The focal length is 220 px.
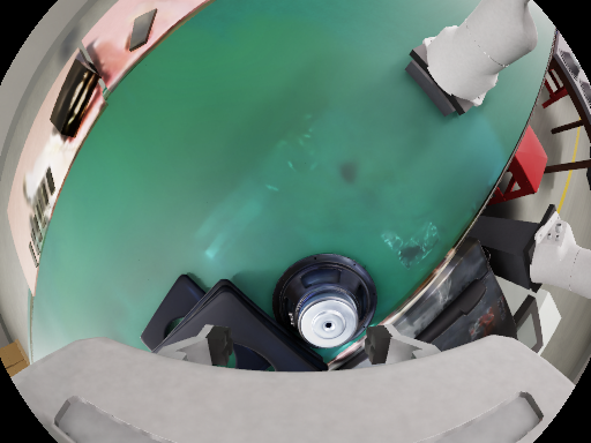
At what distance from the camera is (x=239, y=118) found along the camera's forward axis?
1.352ft

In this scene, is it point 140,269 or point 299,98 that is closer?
point 299,98

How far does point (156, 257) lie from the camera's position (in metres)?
0.438

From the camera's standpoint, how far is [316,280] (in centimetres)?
38.8

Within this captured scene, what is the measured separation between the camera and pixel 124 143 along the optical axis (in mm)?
430

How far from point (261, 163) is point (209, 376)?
1.289 feet

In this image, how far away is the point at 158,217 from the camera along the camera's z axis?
0.432 m

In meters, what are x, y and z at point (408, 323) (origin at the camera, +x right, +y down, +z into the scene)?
(0.234, 0.213, 0.393)

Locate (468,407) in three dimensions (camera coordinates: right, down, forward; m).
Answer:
(0.050, 0.054, 0.034)

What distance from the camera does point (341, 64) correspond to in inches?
15.52

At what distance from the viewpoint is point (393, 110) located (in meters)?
0.394

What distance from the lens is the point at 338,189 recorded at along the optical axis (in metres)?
0.409

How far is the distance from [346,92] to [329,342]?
470 mm

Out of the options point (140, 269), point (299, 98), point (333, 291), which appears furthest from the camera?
point (140, 269)

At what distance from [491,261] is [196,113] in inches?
37.22

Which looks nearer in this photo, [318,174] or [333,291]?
[333,291]

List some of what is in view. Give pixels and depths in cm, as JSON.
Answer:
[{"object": "black speaker", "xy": [346, 300], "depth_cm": 33.4}, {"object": "dark grey slab", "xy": [137, 40], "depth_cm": 39.1}, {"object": "glossy dark box", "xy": [75, 105], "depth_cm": 37.7}]

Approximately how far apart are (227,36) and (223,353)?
621 millimetres
